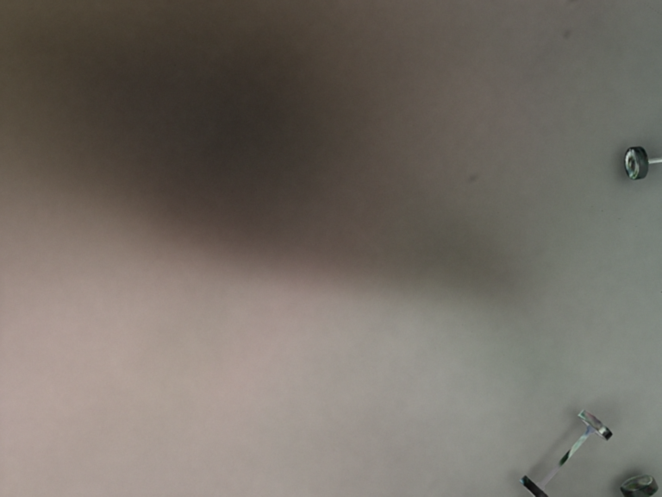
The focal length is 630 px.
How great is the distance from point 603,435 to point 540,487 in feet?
0.077

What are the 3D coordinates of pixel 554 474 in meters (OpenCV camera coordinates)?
(0.066, 0.066, 0.186)

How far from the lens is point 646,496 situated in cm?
18.1

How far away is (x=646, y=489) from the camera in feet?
0.596

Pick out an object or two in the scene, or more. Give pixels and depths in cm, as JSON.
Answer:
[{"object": "toy wheel axle", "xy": [640, 165], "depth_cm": 19.1}]

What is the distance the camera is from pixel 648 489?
0.182 metres

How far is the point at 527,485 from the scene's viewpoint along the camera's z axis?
183 millimetres

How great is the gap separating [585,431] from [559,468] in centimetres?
1.3

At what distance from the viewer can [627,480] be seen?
191 mm

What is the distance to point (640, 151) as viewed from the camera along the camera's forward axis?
0.628ft

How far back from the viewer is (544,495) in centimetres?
18.0

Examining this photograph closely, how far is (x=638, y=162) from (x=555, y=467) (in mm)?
94

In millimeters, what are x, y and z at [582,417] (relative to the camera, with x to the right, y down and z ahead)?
(74, 49, 186)

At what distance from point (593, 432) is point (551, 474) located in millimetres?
17

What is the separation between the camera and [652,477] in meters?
0.186
